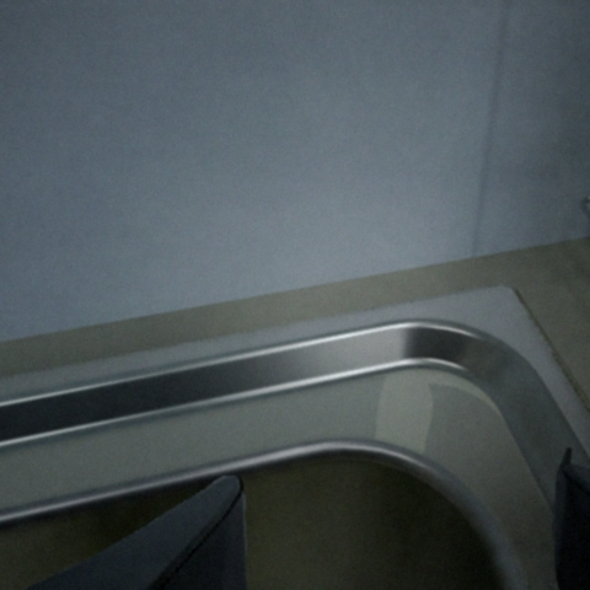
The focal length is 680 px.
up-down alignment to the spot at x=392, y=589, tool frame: Down by 18.9 cm
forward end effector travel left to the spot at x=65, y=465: 14.8 cm
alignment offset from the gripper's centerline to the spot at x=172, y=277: Left by 9.1 cm, down by 3.0 cm
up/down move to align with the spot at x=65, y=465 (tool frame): Down by 8.9 cm
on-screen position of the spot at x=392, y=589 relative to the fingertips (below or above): Below
